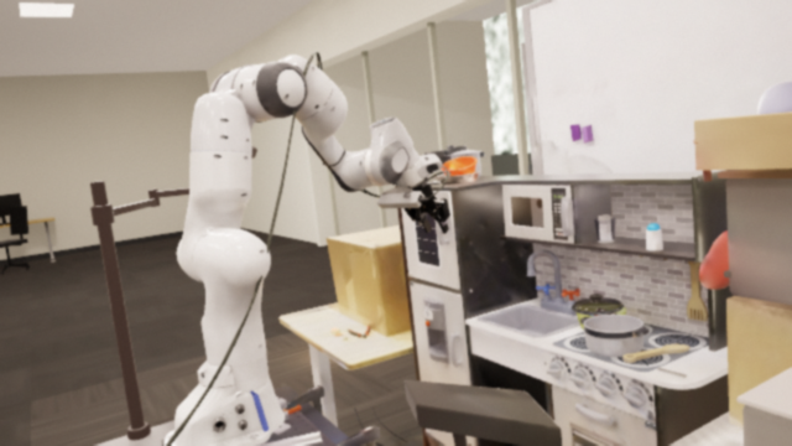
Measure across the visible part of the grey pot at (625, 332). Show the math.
Actual size ≈ 12.1 cm
Edges: (585, 335), (644, 335)
Apparent size = 644 - 585 = 59 px
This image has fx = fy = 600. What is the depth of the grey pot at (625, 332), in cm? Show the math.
Depth = focal length * actual size / apparent size = 600 * 12.1 / 59 = 123.1 cm
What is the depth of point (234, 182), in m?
1.08
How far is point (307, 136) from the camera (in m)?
1.36
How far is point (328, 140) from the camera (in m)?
1.41
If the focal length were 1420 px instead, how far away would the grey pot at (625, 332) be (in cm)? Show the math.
Depth = focal length * actual size / apparent size = 1420 * 12.1 / 59 = 291.2 cm
